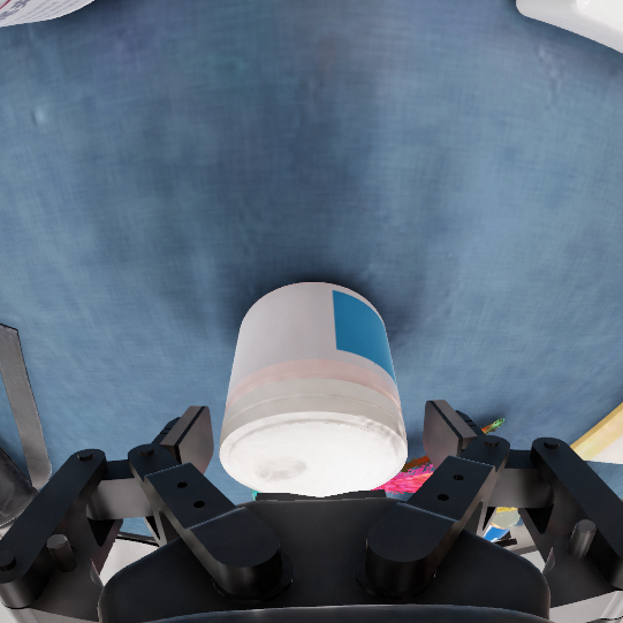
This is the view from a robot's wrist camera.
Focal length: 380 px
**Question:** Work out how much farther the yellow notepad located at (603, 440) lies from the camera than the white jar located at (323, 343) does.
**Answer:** Approximately 0.127 m.

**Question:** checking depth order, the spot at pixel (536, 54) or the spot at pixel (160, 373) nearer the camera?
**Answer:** The spot at pixel (536, 54).

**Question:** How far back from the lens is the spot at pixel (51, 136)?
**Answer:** Approximately 0.115 m.

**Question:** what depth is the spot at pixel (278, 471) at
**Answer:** Approximately 0.138 m.

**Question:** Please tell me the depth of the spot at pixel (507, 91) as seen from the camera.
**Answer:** Approximately 0.108 m.

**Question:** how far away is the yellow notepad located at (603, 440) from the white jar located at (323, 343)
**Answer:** Approximately 0.306 m.

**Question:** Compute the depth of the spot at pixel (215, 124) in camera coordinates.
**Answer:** Approximately 0.120 m.

